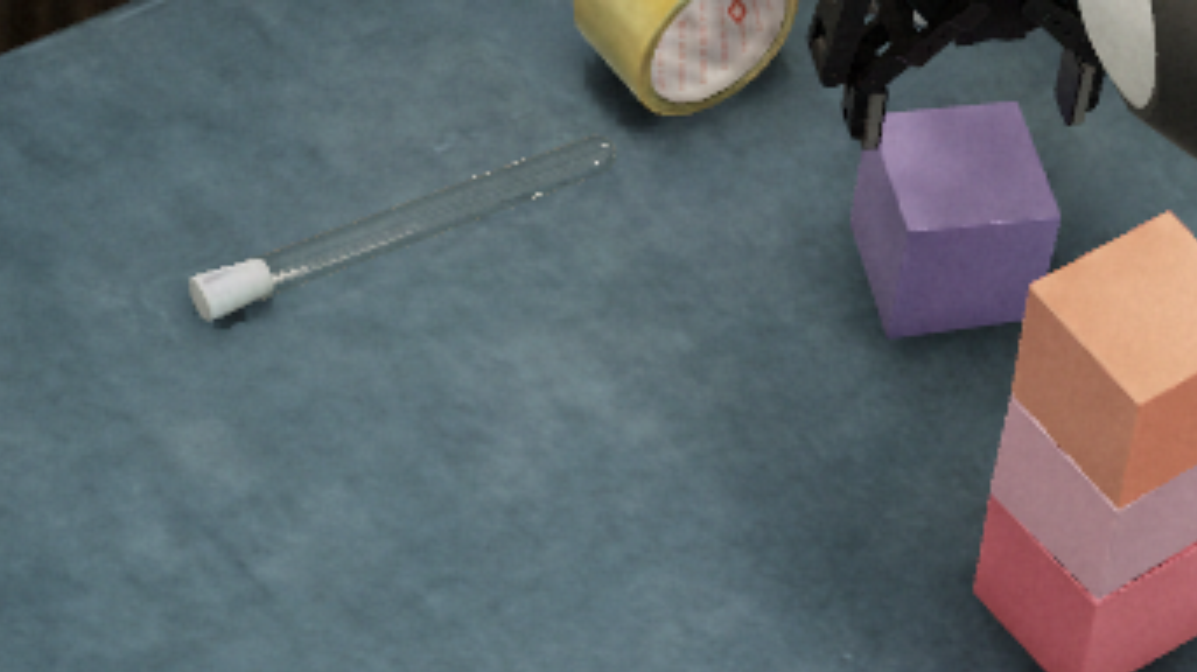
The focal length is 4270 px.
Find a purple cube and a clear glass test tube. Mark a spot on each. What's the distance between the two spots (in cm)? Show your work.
Purple cube: at (967, 239), depth ≈ 184.9 cm
Clear glass test tube: at (425, 215), depth ≈ 187.9 cm
Difference across the image ≈ 23.8 cm
Depth difference = 187.9 - 184.9 = 3.0 cm
Total distance = √(difference across the image² + depth difference²) = √(23.8² + 3.0²) = 24.0 cm
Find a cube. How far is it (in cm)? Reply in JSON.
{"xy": [1055, 600], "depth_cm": 174.9}
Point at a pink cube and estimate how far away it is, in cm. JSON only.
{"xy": [1079, 526], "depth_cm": 170.2}
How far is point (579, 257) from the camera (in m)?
1.897
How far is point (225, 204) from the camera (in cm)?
189.2
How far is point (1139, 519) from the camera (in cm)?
168.9
